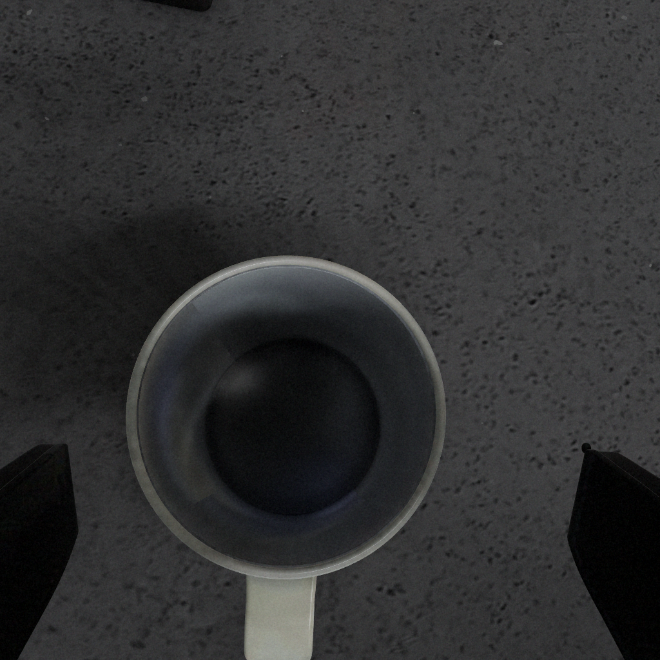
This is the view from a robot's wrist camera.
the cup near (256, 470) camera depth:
23.8 centimetres
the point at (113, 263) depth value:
25.7 centimetres
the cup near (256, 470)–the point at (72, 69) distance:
20.0 centimetres
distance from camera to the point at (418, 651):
23.2 centimetres
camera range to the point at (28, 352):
24.8 centimetres
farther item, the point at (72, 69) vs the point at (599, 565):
The point at (72, 69)
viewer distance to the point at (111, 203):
26.2 centimetres
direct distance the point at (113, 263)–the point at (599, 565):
21.8 centimetres
